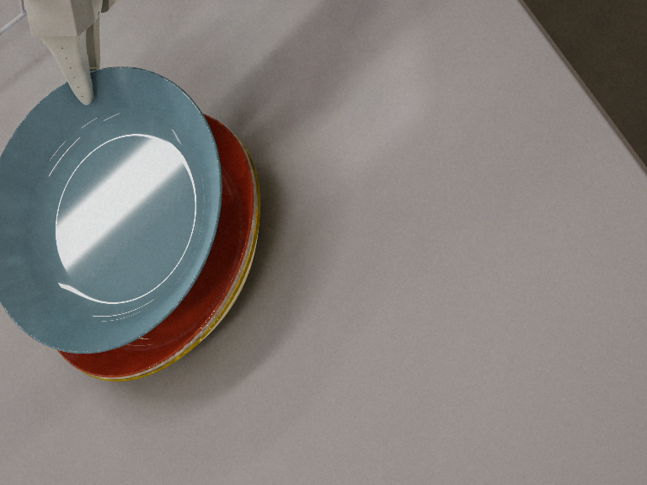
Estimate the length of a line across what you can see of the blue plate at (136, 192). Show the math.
True span: about 20.0 cm
Edge pixels: (56, 349), (149, 70)
Apparent span = sqrt((149 - 56)^2 + (349 - 70)^2) = 294 px
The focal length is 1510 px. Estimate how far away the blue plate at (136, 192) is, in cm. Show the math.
Distance = focal length * true span / apparent span = 1510 * 20.0 / 294 = 102.7 cm
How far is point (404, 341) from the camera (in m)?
0.932
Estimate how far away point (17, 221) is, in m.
1.078
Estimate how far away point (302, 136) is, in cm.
105.3
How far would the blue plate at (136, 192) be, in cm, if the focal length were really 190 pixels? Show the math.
Distance = focal length * true span / apparent span = 190 * 20.0 / 294 = 12.9 cm
